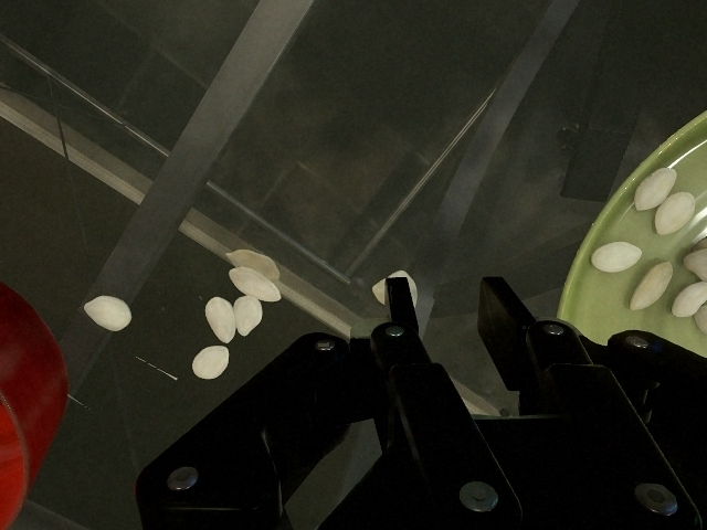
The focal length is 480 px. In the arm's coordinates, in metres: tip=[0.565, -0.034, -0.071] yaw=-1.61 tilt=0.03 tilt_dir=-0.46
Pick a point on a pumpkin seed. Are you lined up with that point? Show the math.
Pumpkin seed: at (611, 262)
Where the gripper would land: (432, 278)
Gap right in the image ≈ 0.066 m
Gap up in the image ≈ 0.010 m
Image right, in the arm's axes = (cos(yaw), sin(yaw)) = (cos(-1.61), sin(-1.61)) = (-0.039, -0.999)
Image up, in the arm's axes = (-sin(yaw), cos(yaw)) = (0.999, -0.039)
Move = gap right × image right + gap up × image up = 0.066 × (-0.039, -0.999) + 0.010 × (0.999, -0.039) = (0.007, -0.066) m
Goal = tip + move = (0.565, -0.034) + (0.007, -0.066) = (0.572, -0.100) m
Distance to move = √(0.007² + (-0.066)²) = 0.066 m
Lined up (within 0.02 m)? 0.066 ≥ 0.02, so no
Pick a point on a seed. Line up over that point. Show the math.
Seed: at (222, 327)
Where the gripper would land: (432, 278)
Gap right in the image ≈ -0.083 m
Gap up in the image ≈ -0.018 m
Image right, in the arm's axes = (cos(yaw), sin(yaw)) = (cos(-1.61), sin(-1.61)) = (-0.039, -0.999)
Image up, in the arm's axes = (-sin(yaw), cos(yaw)) = (0.999, -0.039)
Move = gap right × image right + gap up × image up = -0.083 × (-0.039, -0.999) + (-0.018) × (0.999, -0.039) = (-0.015, 0.084) m
Goal = tip + move = (0.565, -0.034) + (-0.015, 0.084) = (0.550, 0.050) m
Distance to move = √((-0.015)² + 0.084²) = 0.085 m
Lined up already (within 0.02 m)? 0.085 ≥ 0.02, so no
